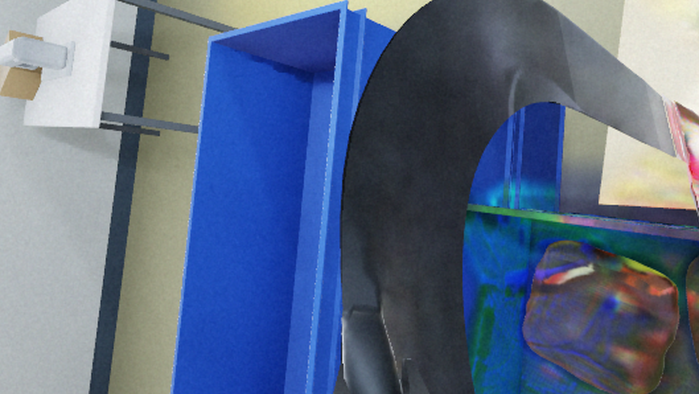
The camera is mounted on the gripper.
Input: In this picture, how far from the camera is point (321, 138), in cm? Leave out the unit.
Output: 143.2
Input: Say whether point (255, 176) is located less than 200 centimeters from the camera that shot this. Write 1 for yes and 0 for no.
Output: 1
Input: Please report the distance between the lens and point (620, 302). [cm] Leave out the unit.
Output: 115.2
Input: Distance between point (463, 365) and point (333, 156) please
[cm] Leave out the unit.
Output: 76.7
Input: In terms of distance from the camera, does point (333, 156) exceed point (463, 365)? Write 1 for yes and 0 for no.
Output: 1
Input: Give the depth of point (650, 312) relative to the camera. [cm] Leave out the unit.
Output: 111.8
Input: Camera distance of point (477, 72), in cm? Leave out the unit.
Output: 17.5
